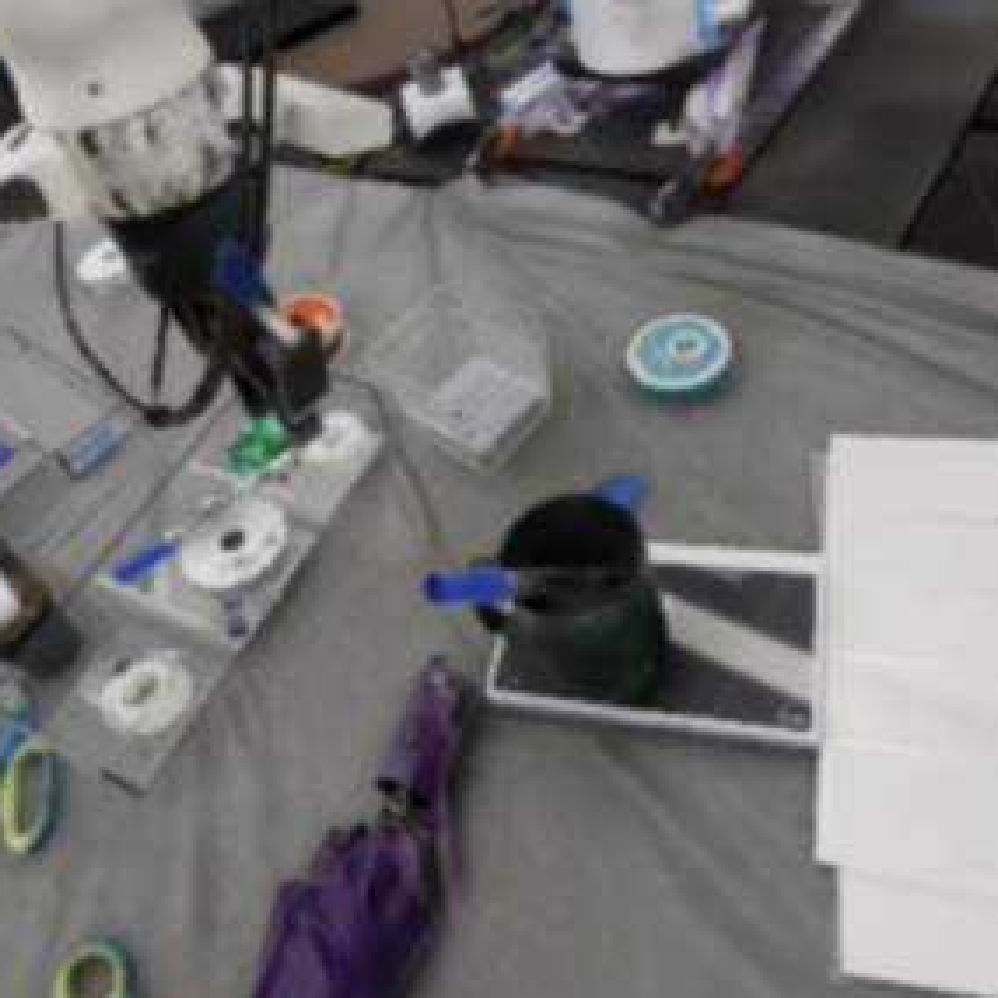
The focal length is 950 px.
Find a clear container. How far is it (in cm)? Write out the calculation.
Position in the image: (460, 337)
Opposite edges: (408, 395), (505, 297)
Size in the image = √((505 - 408)² + (395 - 297)²) = 138 px
True size ≈ 10.7 cm
Distance from the camera = focal length × true size / size in the image = 950 × 10.7 / 138 = 73.7 cm
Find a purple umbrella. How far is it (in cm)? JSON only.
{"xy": [355, 880], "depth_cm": 49.3}
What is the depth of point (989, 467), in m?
0.606
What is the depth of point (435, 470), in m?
0.746
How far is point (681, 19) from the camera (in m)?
0.909
